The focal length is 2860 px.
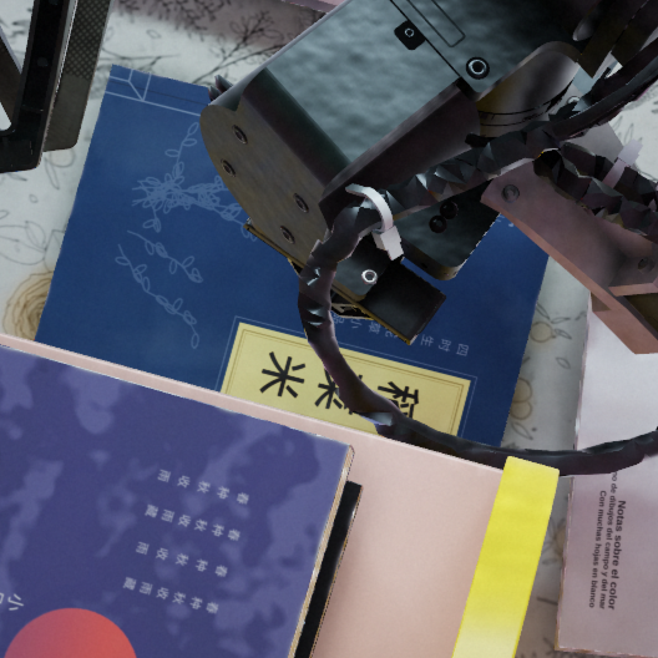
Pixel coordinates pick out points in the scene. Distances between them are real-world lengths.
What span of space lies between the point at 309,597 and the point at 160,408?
0.180ft

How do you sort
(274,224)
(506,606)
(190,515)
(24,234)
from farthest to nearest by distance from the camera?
(24,234), (274,224), (190,515), (506,606)

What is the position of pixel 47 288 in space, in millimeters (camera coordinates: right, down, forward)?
(-108, -15, 1096)

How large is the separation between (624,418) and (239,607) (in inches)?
16.59

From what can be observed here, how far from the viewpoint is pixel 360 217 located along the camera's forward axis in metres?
0.779

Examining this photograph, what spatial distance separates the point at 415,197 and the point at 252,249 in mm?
308

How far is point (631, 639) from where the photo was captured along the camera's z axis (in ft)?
3.382

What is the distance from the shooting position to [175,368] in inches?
42.34

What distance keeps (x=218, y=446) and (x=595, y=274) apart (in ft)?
0.988

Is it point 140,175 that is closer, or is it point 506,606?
point 506,606

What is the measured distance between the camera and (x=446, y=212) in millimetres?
907

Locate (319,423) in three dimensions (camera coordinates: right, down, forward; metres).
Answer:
(-0.002, 0.022, 0.676)

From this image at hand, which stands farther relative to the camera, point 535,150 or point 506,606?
point 535,150

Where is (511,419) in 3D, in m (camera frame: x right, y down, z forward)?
(0.069, 0.034, 1.082)

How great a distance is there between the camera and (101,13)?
2.769 feet

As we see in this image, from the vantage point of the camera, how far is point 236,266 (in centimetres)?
108.3

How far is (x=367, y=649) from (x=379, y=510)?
3.3 cm

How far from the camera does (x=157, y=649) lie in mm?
642

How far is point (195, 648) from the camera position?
2.103 feet

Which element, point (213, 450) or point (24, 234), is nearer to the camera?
point (213, 450)

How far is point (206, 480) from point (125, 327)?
0.437 meters

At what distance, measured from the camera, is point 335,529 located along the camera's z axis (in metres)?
0.657

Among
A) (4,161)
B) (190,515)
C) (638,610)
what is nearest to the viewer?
(190,515)
